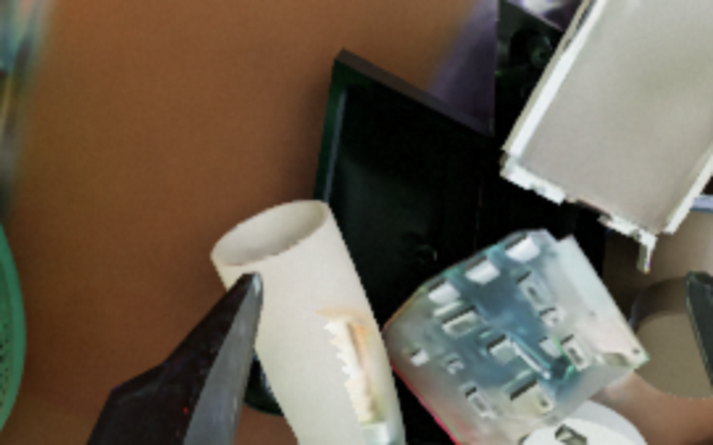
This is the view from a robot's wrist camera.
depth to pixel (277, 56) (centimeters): 20.6
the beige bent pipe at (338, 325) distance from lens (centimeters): 17.2
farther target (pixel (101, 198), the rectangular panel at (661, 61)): pixel (101, 198)
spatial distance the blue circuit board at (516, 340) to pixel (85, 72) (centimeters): 15.4
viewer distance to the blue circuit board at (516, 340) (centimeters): 19.2
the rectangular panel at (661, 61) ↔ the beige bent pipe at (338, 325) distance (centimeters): 10.8
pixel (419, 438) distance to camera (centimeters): 23.0
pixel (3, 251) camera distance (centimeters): 24.8
